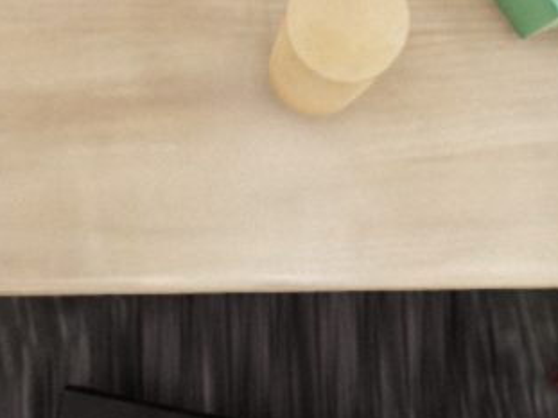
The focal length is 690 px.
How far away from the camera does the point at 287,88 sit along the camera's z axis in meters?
0.249

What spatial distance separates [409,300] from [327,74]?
1120 mm

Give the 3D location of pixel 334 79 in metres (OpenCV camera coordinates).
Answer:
(0.016, -0.038, 0.204)

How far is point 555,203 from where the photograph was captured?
0.938 ft

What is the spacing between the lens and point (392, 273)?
0.927ft

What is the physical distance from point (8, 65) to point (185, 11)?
75 mm

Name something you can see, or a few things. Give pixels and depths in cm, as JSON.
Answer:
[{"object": "beige wooden cylinder block", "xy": [318, 69], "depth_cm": 20.3}]

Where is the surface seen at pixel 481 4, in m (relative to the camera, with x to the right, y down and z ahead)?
(0.084, -0.085, 0.284)

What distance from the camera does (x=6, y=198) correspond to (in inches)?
10.82

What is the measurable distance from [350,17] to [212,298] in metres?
1.088

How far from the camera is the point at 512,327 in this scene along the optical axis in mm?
1291

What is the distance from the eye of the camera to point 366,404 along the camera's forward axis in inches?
50.21

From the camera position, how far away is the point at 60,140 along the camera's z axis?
27.6cm

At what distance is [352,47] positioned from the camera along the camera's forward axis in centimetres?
20.4

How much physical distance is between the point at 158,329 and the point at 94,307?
0.122 meters
